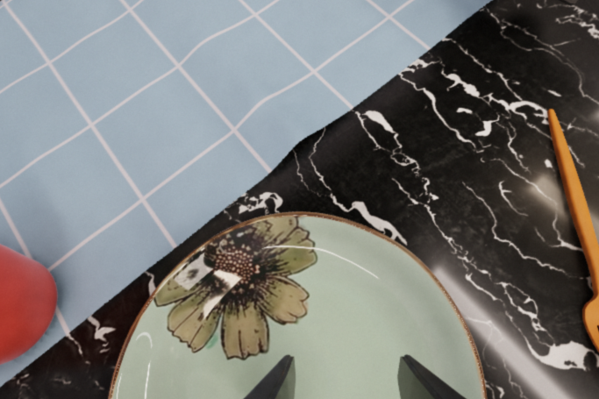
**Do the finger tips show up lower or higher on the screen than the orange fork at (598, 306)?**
lower

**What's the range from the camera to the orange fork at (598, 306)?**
about 22.0 centimeters

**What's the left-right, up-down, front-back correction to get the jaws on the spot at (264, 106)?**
left 5.5 centimeters / up 1.3 centimeters / forward 19.8 centimeters

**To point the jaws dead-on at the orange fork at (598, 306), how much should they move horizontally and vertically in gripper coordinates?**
right 15.4 centimeters / down 7.0 centimeters

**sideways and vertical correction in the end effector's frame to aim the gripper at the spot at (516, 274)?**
right 11.2 centimeters / down 6.3 centimeters

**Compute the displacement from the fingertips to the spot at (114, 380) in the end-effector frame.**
left 12.4 centimeters / down 9.1 centimeters / forward 5.1 centimeters

